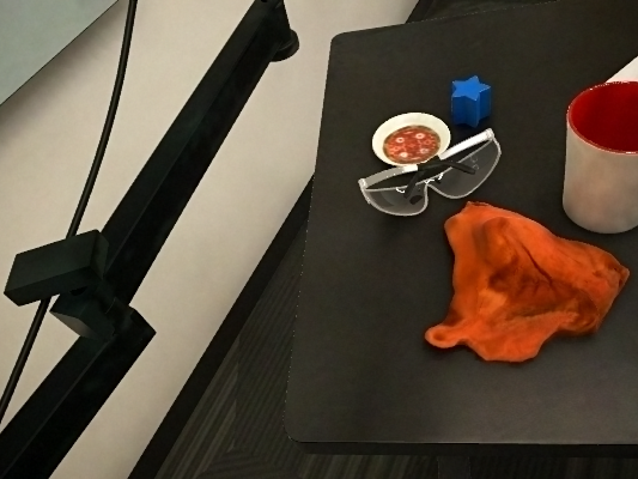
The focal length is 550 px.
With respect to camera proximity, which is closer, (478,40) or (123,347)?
(123,347)

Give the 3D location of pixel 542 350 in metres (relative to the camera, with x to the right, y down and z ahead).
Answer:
(0.184, 0.091, 0.453)

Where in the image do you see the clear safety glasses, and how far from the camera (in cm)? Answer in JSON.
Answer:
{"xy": [480, 163], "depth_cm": 57.4}

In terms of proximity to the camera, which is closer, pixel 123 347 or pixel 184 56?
pixel 123 347

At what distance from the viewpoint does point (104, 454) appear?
45.45 inches

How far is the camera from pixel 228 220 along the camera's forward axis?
1.361 metres

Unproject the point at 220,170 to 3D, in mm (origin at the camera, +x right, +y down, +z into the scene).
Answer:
(-228, -160, 1290)

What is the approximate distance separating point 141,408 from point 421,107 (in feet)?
3.047

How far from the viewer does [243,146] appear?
4.427 feet

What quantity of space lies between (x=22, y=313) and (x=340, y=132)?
0.609 meters

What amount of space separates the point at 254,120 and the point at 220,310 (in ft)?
1.603

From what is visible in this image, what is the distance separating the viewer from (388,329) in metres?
0.495

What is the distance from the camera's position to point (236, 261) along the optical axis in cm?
143.6

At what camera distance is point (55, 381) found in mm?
281

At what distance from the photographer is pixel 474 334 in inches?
18.13

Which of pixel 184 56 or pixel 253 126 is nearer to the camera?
pixel 184 56

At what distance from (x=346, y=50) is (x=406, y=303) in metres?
0.429

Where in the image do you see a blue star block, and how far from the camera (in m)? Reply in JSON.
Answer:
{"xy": [467, 108], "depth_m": 0.618}

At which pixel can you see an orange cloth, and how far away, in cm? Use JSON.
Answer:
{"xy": [579, 283], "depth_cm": 46.1}

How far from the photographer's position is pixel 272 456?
130.5 centimetres
